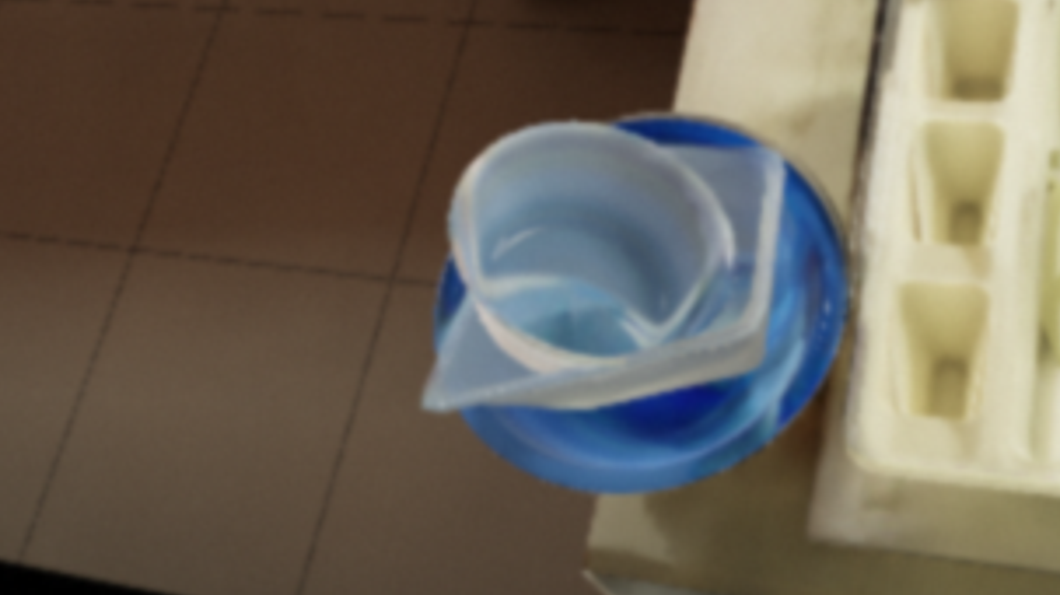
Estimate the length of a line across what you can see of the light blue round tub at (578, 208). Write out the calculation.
True size ≈ 13.2 cm
Edges: (469, 287), (713, 192)
Size in pixels = √((713 - 469)² + (287 - 192)²) = 262 px
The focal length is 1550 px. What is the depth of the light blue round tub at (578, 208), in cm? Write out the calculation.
Depth = focal length · true size / size in pixels = 1550 · 13.2 / 262 = 78.1 cm
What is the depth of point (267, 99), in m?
2.155
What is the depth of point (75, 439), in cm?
200.2
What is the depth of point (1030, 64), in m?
0.795
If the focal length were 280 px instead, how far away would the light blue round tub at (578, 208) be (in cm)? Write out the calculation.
Depth = focal length · true size / size in pixels = 280 · 13.2 / 262 = 14.1 cm
